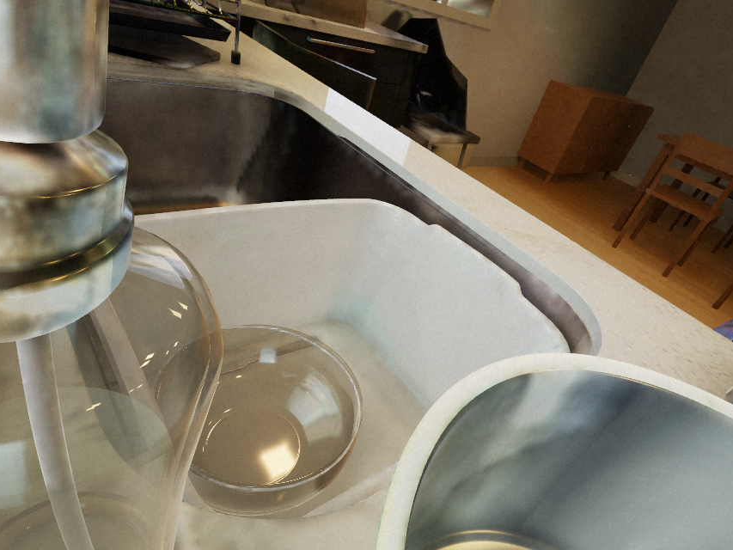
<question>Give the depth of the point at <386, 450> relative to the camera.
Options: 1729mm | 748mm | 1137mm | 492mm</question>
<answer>492mm</answer>
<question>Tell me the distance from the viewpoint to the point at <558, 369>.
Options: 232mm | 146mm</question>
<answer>146mm</answer>
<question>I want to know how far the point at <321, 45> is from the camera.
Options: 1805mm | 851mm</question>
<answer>1805mm</answer>
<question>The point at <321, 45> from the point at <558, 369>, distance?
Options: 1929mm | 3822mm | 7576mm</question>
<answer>1929mm</answer>
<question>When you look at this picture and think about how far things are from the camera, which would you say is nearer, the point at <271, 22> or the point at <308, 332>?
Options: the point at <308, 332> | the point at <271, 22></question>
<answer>the point at <308, 332></answer>
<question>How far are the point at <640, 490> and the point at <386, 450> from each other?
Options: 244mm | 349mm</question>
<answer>349mm</answer>
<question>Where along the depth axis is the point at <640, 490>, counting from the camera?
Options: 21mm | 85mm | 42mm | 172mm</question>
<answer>172mm</answer>
